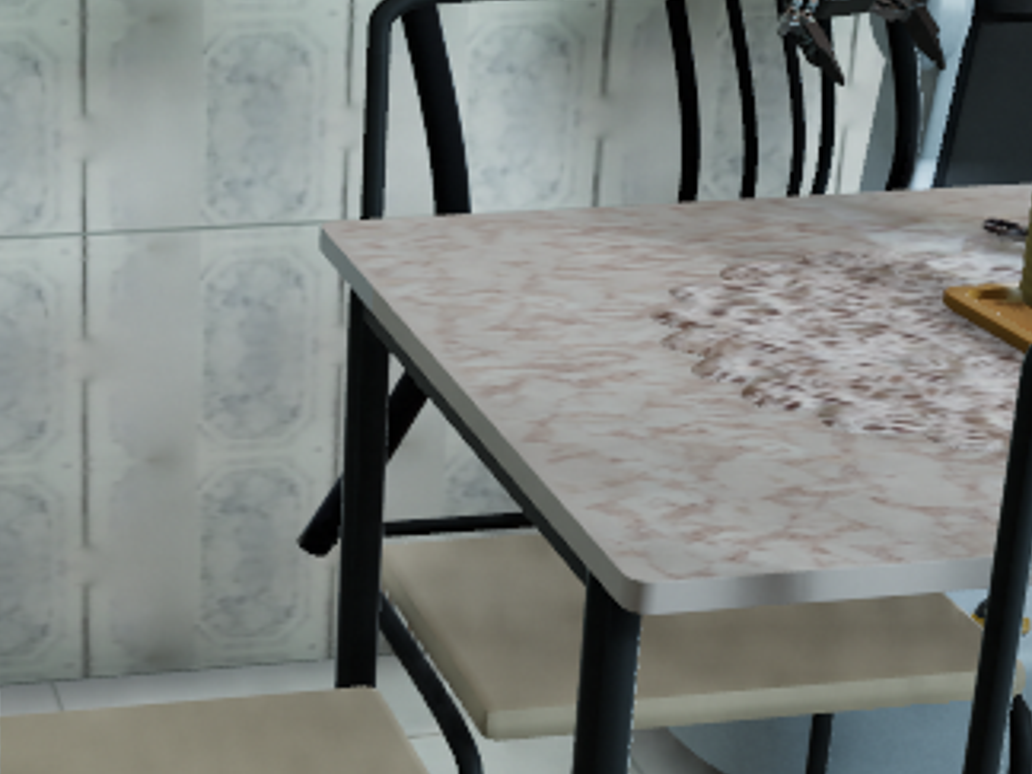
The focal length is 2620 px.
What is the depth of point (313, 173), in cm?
298.8
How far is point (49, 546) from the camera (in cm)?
310.7
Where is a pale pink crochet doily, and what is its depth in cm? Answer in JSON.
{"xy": [810, 339], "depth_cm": 200.2}
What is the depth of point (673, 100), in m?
3.04
